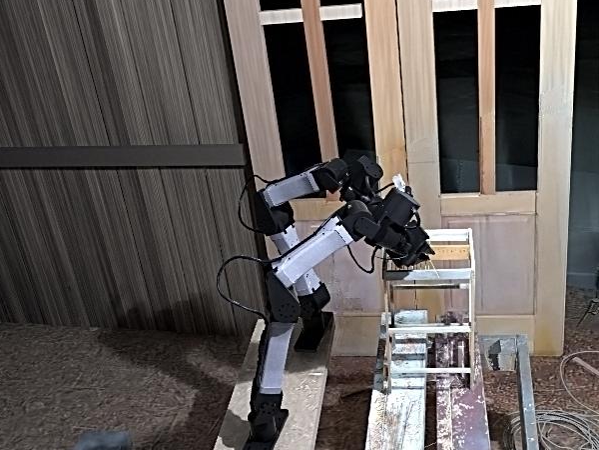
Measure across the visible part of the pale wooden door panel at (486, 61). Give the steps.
Physical size ≈ 56.5 cm
Edge pixels: (400, 61), (575, 61)
Size in the image = 575 − 400 = 175 px
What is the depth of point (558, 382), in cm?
300.4
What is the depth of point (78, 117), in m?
3.159
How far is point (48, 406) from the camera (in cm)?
321.0
